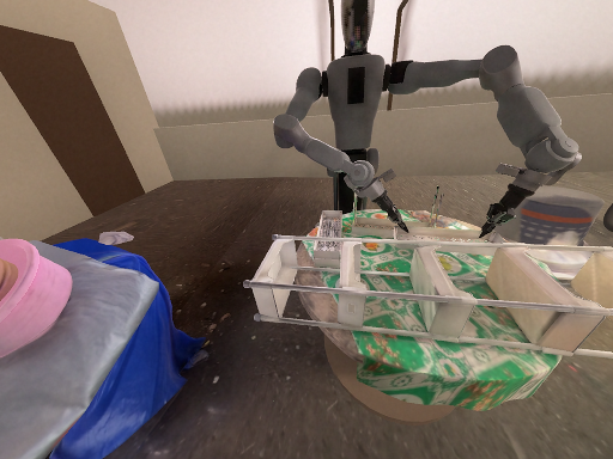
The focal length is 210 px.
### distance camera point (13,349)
429 millimetres.

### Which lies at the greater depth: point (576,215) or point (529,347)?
Point (576,215).

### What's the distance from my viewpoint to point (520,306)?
426 millimetres.

